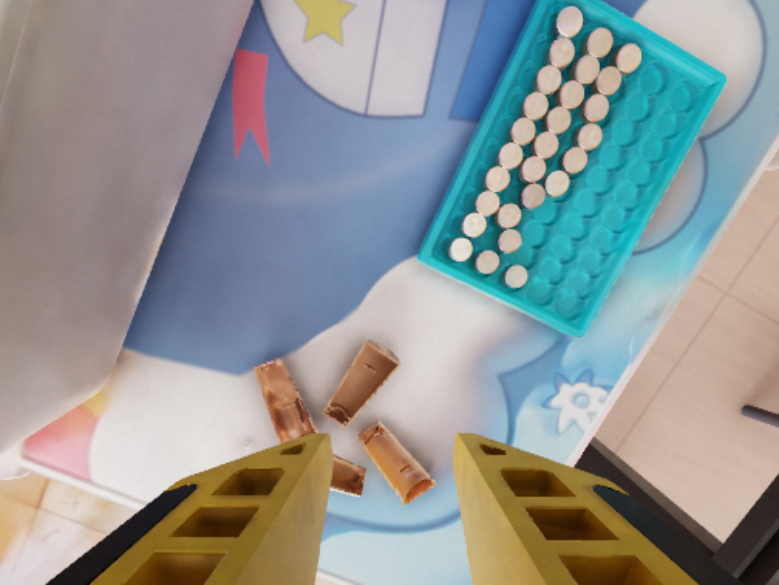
the teal tray @ (674, 98) width, estimated ... 9 cm.
the casing @ (374, 362) depth (from camera) ... 17 cm.
the teal tray @ (674, 98) z-depth ... 15 cm.
